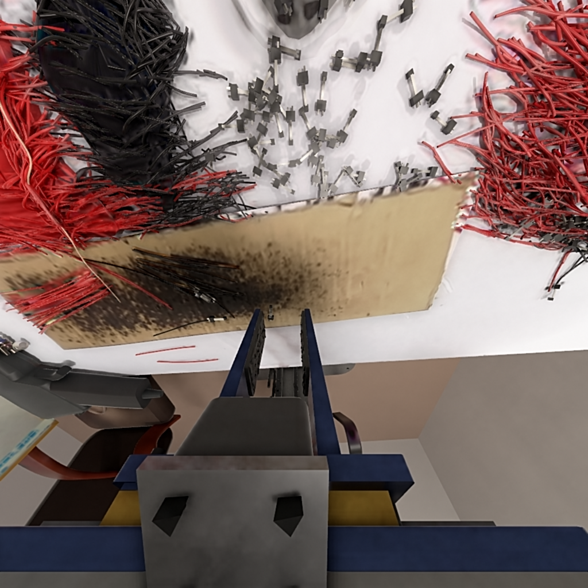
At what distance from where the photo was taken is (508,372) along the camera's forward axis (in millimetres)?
1019

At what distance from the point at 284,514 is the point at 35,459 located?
0.946m

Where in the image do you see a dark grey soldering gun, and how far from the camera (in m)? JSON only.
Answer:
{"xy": [34, 384], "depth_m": 0.205}

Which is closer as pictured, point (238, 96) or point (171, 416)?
point (238, 96)

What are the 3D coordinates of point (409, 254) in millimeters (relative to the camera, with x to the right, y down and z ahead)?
(100, -34, 155)

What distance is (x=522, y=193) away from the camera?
0.132 metres

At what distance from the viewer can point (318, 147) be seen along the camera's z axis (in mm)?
118

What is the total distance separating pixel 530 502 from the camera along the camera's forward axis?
0.964 m

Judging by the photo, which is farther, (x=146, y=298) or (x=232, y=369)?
(x=146, y=298)

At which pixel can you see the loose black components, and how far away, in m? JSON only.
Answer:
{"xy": [256, 98], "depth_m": 0.109}

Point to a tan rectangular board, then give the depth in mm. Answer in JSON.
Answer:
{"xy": [331, 279], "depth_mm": 164}

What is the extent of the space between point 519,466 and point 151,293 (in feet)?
6.207

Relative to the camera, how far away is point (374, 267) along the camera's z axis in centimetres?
16.0

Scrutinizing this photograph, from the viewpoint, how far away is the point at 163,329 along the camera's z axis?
0.633ft

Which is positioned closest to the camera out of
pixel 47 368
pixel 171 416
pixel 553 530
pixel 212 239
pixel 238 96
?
pixel 553 530

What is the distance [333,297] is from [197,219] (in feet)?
0.436

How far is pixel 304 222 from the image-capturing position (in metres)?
0.141

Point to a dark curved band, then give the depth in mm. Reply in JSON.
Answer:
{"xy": [347, 425], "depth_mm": 757}

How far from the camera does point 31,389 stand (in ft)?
0.678

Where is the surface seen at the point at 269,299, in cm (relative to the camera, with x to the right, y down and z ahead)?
(-2.4, 0.5, 17.4)

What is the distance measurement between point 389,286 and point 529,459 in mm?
1662
